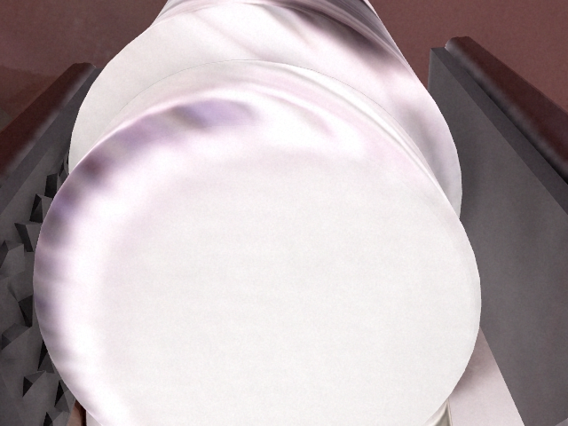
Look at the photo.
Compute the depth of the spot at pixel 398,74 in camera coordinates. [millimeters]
60 millimeters
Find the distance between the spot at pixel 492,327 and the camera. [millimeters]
65 millimeters
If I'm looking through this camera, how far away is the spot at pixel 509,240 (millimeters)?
58 millimeters
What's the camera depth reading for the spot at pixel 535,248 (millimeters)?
52 millimeters
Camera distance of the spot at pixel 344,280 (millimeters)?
47 millimeters
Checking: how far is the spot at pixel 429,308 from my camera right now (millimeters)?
49 millimeters
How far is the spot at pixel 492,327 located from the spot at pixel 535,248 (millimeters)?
16 millimeters
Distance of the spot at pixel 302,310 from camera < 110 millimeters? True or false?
true
